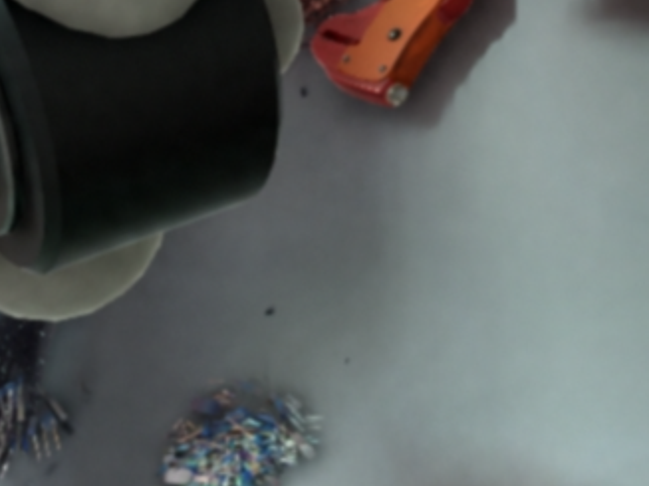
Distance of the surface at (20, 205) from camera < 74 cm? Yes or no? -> yes
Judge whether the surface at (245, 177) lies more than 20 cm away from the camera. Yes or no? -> yes
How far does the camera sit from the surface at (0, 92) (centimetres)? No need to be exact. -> 30
